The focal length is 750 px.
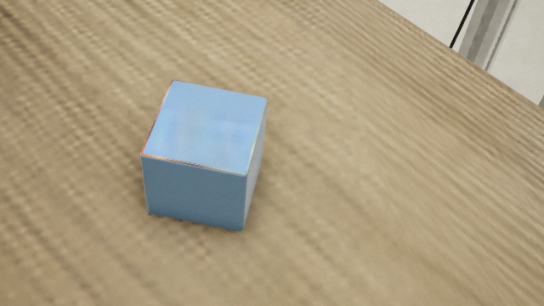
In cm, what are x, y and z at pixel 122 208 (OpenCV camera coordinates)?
(-4.5, 1.7, 22.7)

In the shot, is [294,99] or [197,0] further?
[197,0]

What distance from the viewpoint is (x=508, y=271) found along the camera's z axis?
0.223 metres

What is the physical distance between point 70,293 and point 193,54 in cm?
9.8

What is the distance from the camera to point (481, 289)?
21.9cm

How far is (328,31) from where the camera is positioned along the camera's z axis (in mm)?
280

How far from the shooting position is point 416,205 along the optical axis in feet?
0.771

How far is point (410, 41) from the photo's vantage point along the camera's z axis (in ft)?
0.917

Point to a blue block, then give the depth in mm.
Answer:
[184,158], 202 mm

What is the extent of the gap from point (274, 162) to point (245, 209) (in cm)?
3.0

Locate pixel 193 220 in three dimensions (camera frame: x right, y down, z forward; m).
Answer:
(-0.023, 0.020, 0.223)

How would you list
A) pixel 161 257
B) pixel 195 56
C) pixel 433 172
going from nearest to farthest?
pixel 161 257 → pixel 433 172 → pixel 195 56

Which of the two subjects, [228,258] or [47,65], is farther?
[47,65]

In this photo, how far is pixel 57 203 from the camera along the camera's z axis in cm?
22.6

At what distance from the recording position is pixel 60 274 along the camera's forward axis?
21.2cm

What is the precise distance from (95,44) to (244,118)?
0.083 m

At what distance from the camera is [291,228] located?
0.744ft

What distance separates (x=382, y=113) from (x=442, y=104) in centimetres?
2.2
